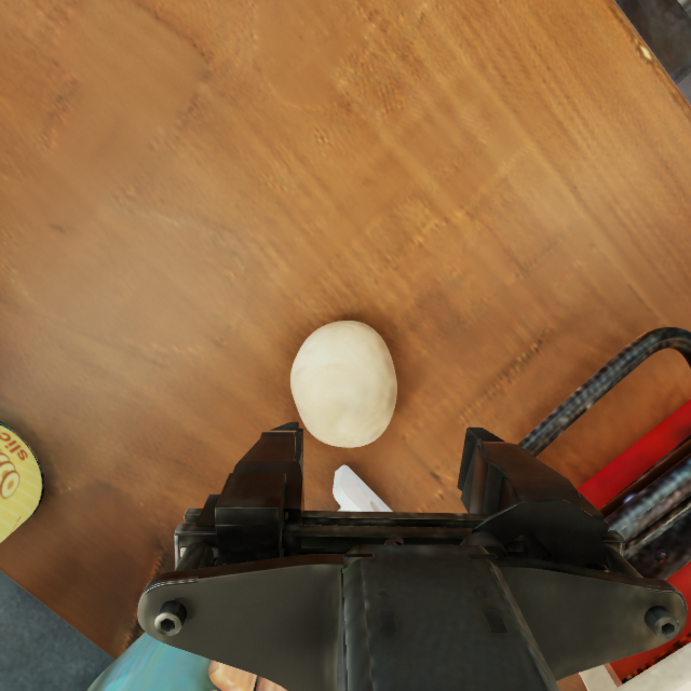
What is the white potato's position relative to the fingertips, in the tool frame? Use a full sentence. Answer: Using the gripper's own axes, the move from the fingertips to the white potato is 0.8 centimeters to the left, 1.2 centimeters up and 4.2 centimeters forward.
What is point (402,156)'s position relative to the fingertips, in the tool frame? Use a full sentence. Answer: Using the gripper's own axes, the move from the fingertips to point (402,156) is 1.2 centimeters to the right, 9.9 centimeters up and 7.2 centimeters forward.
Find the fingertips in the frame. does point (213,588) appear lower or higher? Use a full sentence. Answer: In the frame, point (213,588) appears lower than the fingertips.
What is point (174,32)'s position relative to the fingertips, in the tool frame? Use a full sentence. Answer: Using the gripper's own axes, the move from the fingertips to point (174,32) is 8.0 centimeters to the left, 14.5 centimeters up and 7.3 centimeters forward.
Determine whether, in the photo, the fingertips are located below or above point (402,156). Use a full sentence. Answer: The fingertips appear below point (402,156) in the photo.
